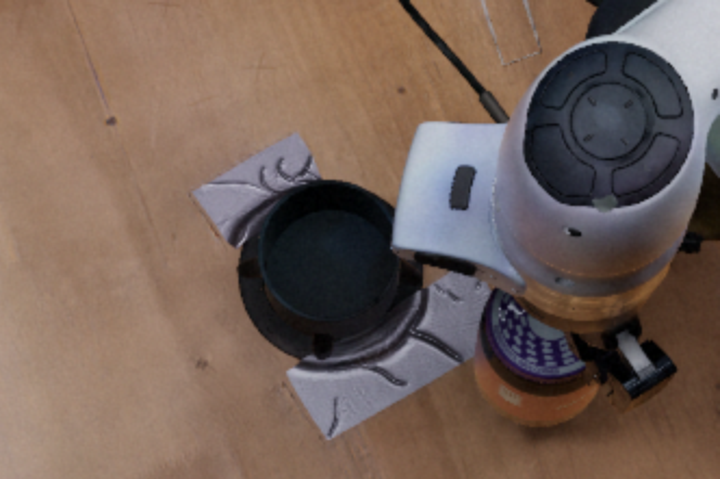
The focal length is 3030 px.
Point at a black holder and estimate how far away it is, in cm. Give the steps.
Pixel: (337, 319)
Edges: (275, 144), (419, 387)
Size in the image = sqrt((419 - 275)**2 + (387 - 144)**2) = 282 px
Physical size ~ 16.5 cm
Depth = focal length * physical size / size in the image = 3030 * 16.5 / 282 = 177.3 cm
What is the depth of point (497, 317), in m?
1.564
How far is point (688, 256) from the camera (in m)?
1.731
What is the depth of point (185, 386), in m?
1.734
